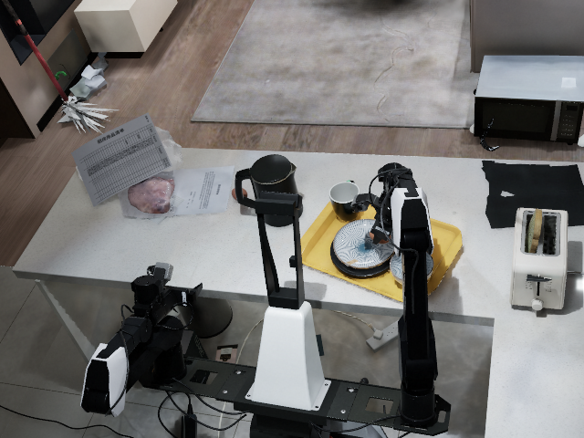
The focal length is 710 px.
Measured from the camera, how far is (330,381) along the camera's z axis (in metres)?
1.853

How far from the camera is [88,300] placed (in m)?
2.541

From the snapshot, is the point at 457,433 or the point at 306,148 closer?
the point at 457,433

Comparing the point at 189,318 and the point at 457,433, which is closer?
the point at 457,433

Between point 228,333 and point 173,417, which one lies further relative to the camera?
point 228,333

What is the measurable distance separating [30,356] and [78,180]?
100.7cm

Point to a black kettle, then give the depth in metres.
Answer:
[272,174], 2.046 metres

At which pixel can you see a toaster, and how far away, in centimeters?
[544, 278], 167.7 centimeters

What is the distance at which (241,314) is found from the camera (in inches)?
119.12

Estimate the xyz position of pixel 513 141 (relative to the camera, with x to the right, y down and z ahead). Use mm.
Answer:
(1079, -376, 3457)

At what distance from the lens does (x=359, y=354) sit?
2784 millimetres

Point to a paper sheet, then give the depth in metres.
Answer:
[123, 153], 2.381 metres

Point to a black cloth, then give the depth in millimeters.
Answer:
[520,181], 2106 millimeters

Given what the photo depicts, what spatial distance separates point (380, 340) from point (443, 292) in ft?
3.052

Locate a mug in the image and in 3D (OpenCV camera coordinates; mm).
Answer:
(343,197), at (155, -64, 2135)

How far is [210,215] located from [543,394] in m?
1.118

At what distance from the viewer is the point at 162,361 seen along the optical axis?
1.862 metres

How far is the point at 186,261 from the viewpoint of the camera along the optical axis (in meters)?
2.134

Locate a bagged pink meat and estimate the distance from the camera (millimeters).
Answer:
(151, 196), 2316 millimeters

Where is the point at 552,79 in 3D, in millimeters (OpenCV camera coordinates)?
(1208, -645, 3286)

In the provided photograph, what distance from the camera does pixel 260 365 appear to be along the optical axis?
1771 millimetres

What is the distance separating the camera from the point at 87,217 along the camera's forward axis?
2.351m

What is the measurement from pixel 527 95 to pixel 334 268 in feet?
5.626
